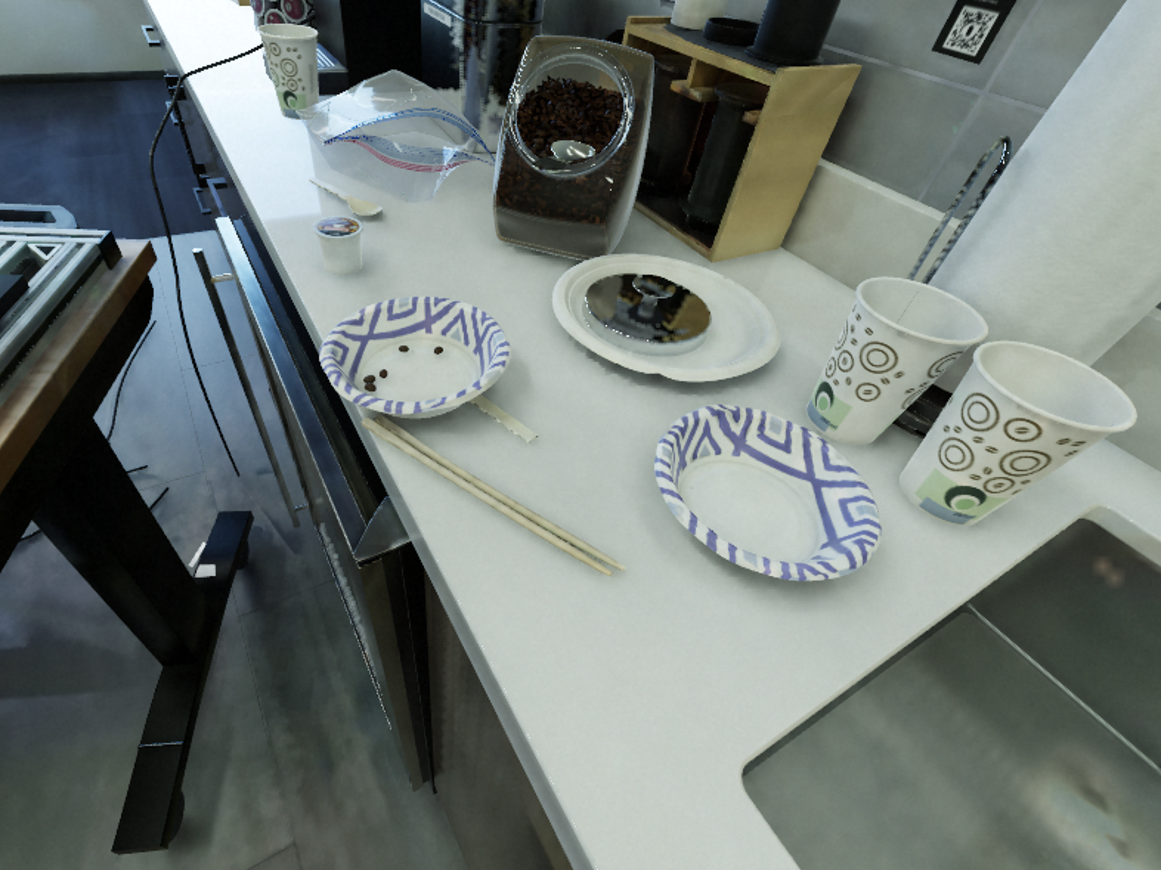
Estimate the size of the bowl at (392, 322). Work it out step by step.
Physical size ≈ 15.0 cm
Edge pixels: (319, 357), (510, 357)
Size in the image = 510 − 319 = 191 px
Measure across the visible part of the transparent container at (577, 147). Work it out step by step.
Physical size ≈ 15.2 cm
Edge pixels: (500, 132), (643, 160)
Size in the image = √((643 − 500)² + (160 − 132)²) = 146 px
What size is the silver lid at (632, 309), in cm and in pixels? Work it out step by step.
Physical size ≈ 12.7 cm
Edge pixels: (585, 293), (707, 334)
Size in the image = √((707 − 585)² + (334 − 293)²) = 129 px
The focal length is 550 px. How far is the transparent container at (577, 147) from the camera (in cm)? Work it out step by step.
Distance = focal length × physical size ÷ size in the image = 550 × 15.2 ÷ 146 = 57.3 cm
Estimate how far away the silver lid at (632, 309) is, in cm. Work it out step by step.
Distance = focal length × physical size ÷ size in the image = 550 × 12.7 ÷ 129 = 54.1 cm
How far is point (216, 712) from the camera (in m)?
1.062
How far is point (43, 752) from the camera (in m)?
0.993
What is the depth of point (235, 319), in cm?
193.4
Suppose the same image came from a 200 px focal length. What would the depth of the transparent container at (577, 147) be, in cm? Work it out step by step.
Distance = focal length × physical size ÷ size in the image = 200 × 15.2 ÷ 146 = 20.8 cm
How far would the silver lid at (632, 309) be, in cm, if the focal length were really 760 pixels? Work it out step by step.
Distance = focal length × physical size ÷ size in the image = 760 × 12.7 ÷ 129 = 74.8 cm
